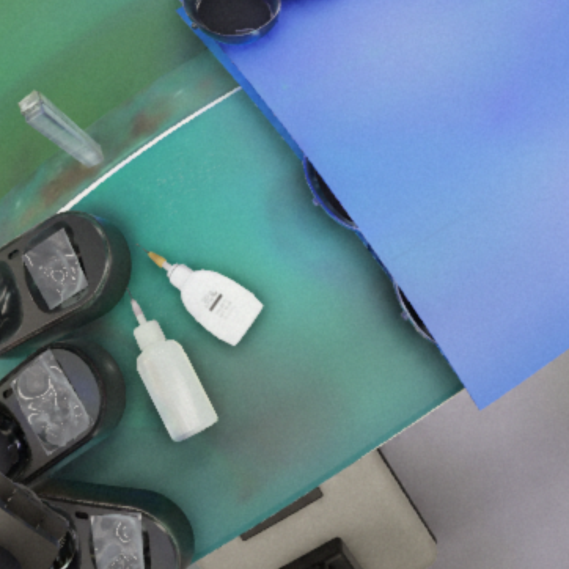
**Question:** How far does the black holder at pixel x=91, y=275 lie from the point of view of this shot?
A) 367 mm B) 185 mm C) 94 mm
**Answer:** A

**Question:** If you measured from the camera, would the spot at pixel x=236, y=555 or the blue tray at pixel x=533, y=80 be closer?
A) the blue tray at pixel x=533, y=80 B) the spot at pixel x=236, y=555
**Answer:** A

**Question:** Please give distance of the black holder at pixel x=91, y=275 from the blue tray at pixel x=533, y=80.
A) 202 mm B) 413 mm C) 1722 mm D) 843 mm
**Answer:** B

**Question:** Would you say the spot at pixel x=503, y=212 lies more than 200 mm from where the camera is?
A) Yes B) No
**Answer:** A

